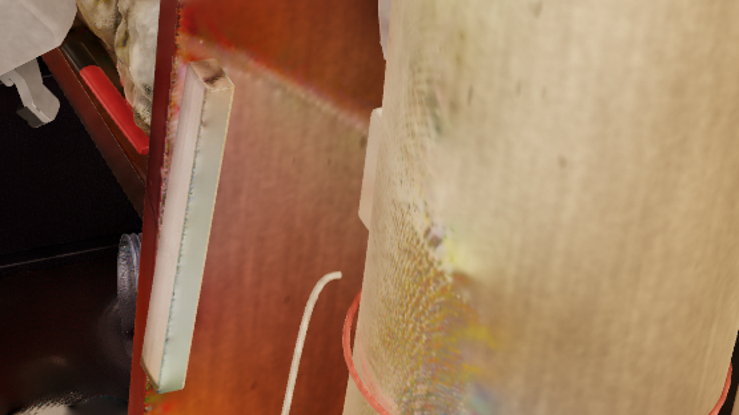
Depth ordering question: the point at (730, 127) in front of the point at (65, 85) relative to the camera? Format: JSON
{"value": true}
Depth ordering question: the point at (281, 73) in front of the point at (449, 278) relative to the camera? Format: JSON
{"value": false}
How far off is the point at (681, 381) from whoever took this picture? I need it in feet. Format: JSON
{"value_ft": 4.7}
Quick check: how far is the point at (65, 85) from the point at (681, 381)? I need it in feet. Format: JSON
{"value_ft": 1.7}
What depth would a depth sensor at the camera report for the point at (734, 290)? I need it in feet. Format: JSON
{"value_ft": 4.6}
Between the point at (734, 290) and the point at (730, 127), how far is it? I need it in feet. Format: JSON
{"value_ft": 0.4}
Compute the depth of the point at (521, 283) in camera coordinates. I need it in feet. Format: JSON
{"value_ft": 4.4}
